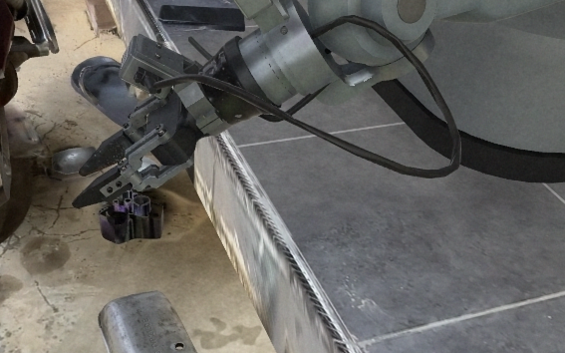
| nearer the camera, the black phone located at column 195, row 13 or the worn metal cover located at column 147, row 348 | The worn metal cover. |
| pixel column 397, row 76 / the worn metal cover located at column 147, row 348 distance | 51 centimeters. |
| pixel column 116, row 323 camera distance | 94 centimeters. |
| foreground pick, pixel column 506, row 56 vs pixel column 397, row 76 | Pixel column 397, row 76. |
| range to pixel column 450, row 92 | 97 centimeters. |
| pixel column 118, row 350 depth value | 91 centimeters. |
| distance from camera to pixel column 214, row 89 | 58 centimeters. |
| point-to-point distance pixel column 506, row 56–the black phone located at column 195, row 13 | 71 centimeters. |
